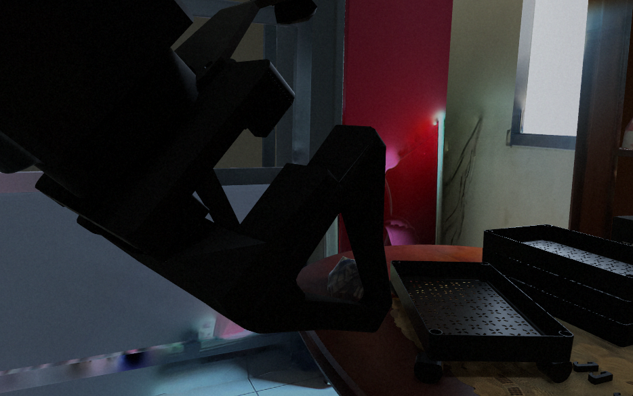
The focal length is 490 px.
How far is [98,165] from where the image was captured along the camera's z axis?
143 mm

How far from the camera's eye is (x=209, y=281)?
12.1 cm

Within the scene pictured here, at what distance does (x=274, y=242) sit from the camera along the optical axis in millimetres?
123

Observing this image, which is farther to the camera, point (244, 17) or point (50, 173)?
point (244, 17)

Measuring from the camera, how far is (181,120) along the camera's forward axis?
5.92 inches

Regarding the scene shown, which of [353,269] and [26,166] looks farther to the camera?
[353,269]

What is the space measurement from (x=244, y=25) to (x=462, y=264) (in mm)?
834

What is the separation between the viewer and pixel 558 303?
83.0cm

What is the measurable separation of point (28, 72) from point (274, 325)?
0.084 metres

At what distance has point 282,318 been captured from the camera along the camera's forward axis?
132 millimetres

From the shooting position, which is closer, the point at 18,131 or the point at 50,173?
the point at 18,131

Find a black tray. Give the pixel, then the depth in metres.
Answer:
(623, 253), 0.914 metres

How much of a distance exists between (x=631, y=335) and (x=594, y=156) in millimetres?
492

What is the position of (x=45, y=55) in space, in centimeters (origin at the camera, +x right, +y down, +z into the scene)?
(-6.3, -3.3, 11.5)

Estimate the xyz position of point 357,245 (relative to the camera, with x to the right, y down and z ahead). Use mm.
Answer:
(14, 16, 170)

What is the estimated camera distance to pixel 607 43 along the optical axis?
3.452ft

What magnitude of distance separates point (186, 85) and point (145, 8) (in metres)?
0.030

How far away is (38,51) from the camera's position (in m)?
0.114
